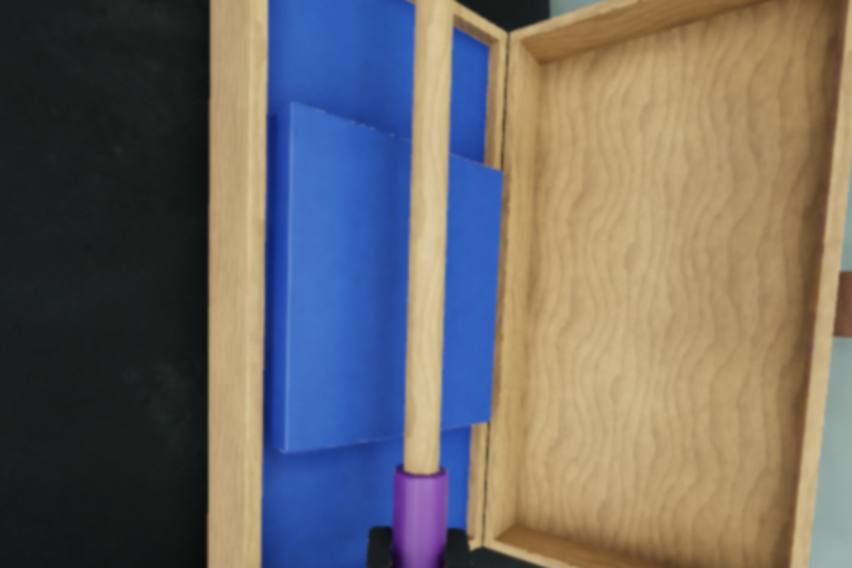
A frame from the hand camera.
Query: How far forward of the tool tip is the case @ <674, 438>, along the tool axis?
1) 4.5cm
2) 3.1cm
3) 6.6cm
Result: 3)
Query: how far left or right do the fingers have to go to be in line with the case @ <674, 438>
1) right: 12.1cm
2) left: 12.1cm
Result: 1)
